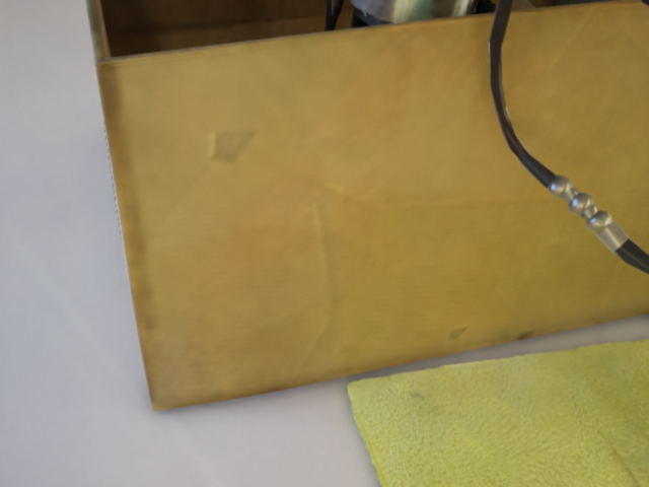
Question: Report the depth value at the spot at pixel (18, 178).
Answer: 673 mm.

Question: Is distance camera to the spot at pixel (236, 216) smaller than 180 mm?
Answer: Nope.

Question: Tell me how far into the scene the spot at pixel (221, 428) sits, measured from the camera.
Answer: 480 mm.

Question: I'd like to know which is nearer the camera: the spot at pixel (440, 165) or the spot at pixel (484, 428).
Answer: The spot at pixel (440, 165).

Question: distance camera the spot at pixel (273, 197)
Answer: 395 mm.

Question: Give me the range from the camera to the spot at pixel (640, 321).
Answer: 572 mm.

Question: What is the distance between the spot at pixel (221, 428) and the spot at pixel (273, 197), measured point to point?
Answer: 174 mm.

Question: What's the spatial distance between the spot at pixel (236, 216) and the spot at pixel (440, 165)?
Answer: 118 mm.

